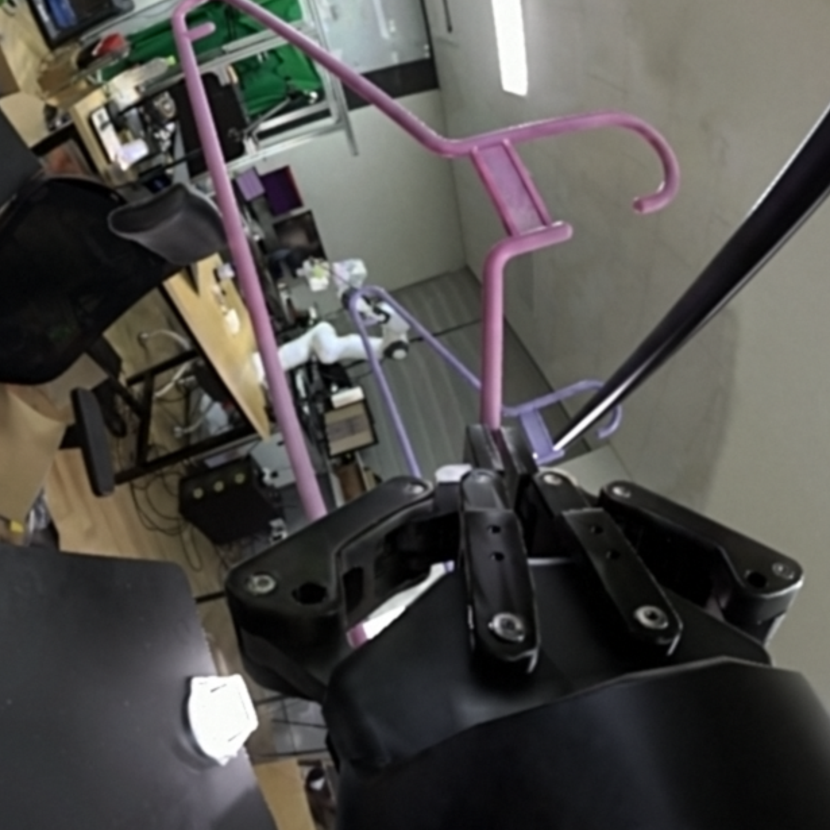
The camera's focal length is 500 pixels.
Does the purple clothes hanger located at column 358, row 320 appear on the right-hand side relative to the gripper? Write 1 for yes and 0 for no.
0
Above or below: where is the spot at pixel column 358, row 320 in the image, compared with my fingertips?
Above.
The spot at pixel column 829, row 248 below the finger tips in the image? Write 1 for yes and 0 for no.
0.
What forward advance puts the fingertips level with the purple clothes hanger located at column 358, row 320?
12.2 in.
